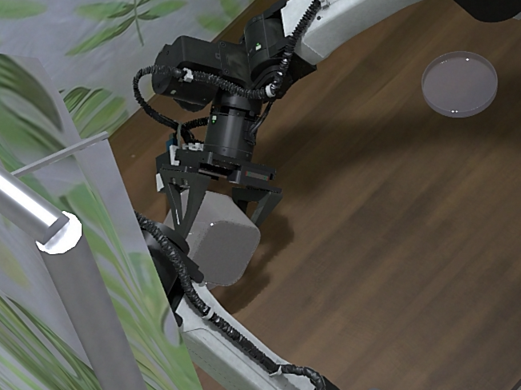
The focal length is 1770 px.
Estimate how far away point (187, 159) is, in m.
1.967
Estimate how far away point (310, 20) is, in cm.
188.6
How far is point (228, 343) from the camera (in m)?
1.717
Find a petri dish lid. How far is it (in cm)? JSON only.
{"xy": [450, 74], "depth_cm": 217.6}
